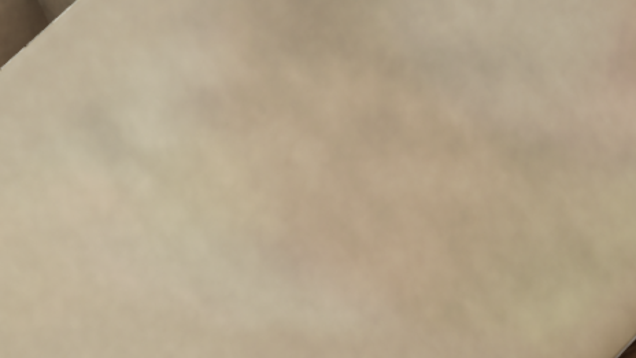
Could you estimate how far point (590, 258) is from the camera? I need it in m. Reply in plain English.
Roughly 0.555 m.

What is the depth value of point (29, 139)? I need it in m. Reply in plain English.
Roughly 0.510 m.

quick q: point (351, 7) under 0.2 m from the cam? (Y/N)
N

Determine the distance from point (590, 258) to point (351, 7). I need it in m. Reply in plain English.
Roughly 0.060 m in a straight line.

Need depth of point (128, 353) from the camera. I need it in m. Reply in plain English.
Its depth is about 0.518 m.

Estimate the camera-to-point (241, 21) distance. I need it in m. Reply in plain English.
0.526 m or so.

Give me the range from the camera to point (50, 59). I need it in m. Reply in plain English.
Looks like 0.512 m.

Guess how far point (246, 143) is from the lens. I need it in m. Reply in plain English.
The depth is 0.526 m.

